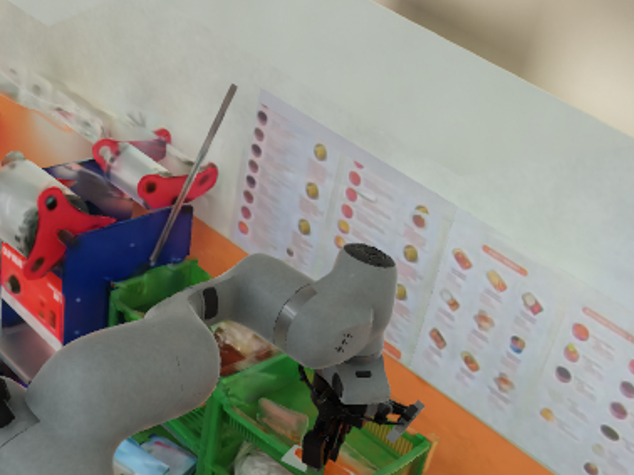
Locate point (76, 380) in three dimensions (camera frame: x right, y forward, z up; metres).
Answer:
(-0.227, 1.057, -0.136)

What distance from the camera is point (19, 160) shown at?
1.85 metres

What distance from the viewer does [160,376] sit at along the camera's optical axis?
3.590 ft

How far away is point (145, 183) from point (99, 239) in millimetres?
129

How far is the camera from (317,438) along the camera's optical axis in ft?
4.70

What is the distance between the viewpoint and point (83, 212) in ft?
5.99

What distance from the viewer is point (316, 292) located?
131.8cm

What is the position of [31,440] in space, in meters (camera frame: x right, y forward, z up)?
(-0.269, 1.052, -0.192)

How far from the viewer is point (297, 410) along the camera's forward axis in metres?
1.73

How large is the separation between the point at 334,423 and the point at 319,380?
7.2 cm

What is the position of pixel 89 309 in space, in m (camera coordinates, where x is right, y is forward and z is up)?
(-0.382, 1.892, -0.123)

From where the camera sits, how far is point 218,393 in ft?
5.42

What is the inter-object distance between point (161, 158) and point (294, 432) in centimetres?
66.8

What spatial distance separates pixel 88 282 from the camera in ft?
6.09

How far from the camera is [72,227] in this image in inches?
71.81

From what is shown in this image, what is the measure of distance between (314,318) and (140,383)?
0.28m

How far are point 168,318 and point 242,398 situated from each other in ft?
1.88
